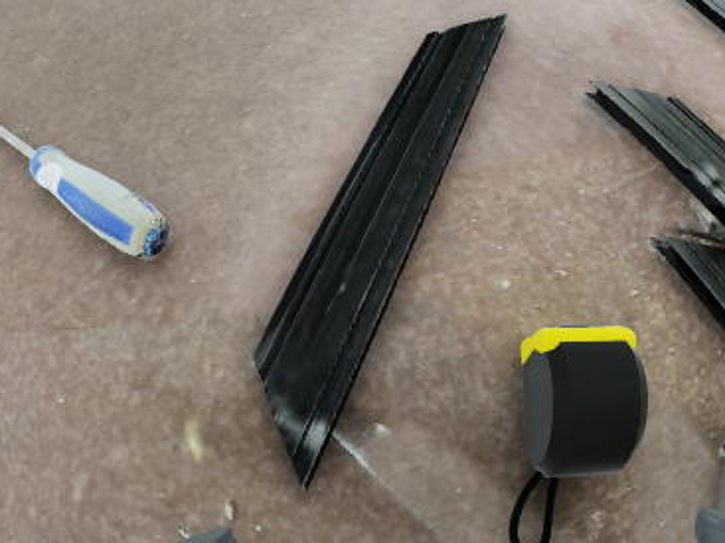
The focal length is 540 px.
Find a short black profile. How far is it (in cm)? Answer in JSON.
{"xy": [309, 395], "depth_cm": 21.0}
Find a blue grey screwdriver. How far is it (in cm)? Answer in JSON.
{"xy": [87, 192], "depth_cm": 24.6}
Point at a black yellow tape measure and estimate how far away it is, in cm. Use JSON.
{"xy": [591, 403], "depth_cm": 16.6}
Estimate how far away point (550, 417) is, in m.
0.172
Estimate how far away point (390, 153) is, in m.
0.280
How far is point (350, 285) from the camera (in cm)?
23.8
